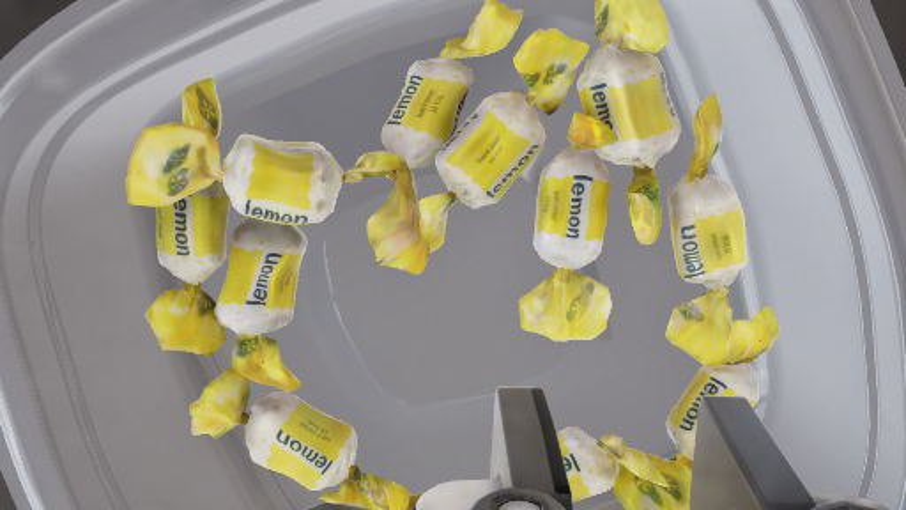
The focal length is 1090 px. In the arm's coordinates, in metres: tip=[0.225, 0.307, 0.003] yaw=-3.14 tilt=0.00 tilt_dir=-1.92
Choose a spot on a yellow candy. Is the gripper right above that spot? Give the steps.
Yellow candy: pixel (625, 87)
Spot straight below the gripper: (566, 308)
Gap right in the image ≈ 0.007 m
Gap up in the image ≈ 0.048 m
Image right, in the arm's axes = (cos(yaw), sin(yaw)) = (cos(-3.14), sin(-3.14)) = (-1.000, -0.002)
Image up, in the arm's axes = (-sin(yaw), cos(yaw)) = (0.002, -1.000)
Move = gap right * image right + gap up * image up = 0.007 * (-1.000, -0.002) + 0.048 * (0.002, -1.000) = (-0.007, -0.048) m
Goal = tip + move = (0.225, 0.307) + (-0.007, -0.048) = (0.218, 0.259) m
Length of the move = sqrt((-0.007)^2 + (-0.048)^2) = 0.049 m
Lined up (within 0.02 m)? 0.049 >= 0.02, so no
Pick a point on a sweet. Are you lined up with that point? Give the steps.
Sweet: pixel (579, 213)
Spot straight below the gripper: (566, 308)
Gap right in the image ≈ 0.001 m
Gap up in the image ≈ 0.021 m
Image right, in the arm's axes = (cos(yaw), sin(yaw)) = (cos(-3.14), sin(-3.14)) = (-1.000, -0.002)
Image up, in the arm's axes = (-sin(yaw), cos(yaw)) = (0.002, -1.000)
Move = gap right * image right + gap up * image up = 0.001 * (-1.000, -0.002) + 0.021 * (0.002, -1.000) = (-0.001, -0.021) m
Goal = tip + move = (0.225, 0.307) + (-0.001, -0.021) = (0.224, 0.286) m
Length of the move = sqrt((-0.001)^2 + (-0.021)^2) = 0.021 m
Lined up (within 0.02 m)? 0.021 >= 0.02, so no
